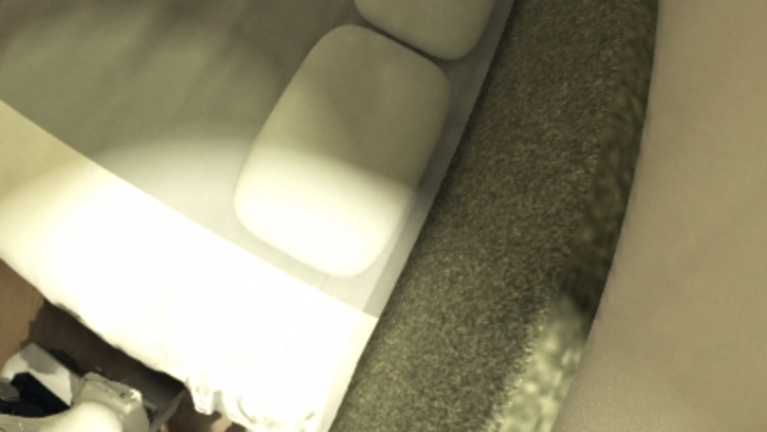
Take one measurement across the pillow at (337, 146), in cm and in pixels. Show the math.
Actual size ≈ 40.4 cm
Opposite edges: (272, 114), (417, 186)
Size in pixels = √((417 − 272)² + (186 − 114)²) = 162 px
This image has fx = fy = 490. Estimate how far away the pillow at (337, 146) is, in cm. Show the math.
Depth = focal length × actual size ÷ size in pixels = 490 × 40.4 ÷ 162 = 122.2 cm
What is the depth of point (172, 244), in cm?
118.9
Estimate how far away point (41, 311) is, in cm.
159.9
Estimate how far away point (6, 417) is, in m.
0.606
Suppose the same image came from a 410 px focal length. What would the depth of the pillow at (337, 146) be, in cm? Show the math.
Depth = focal length × actual size ÷ size in pixels = 410 × 40.4 ÷ 162 = 102.2 cm
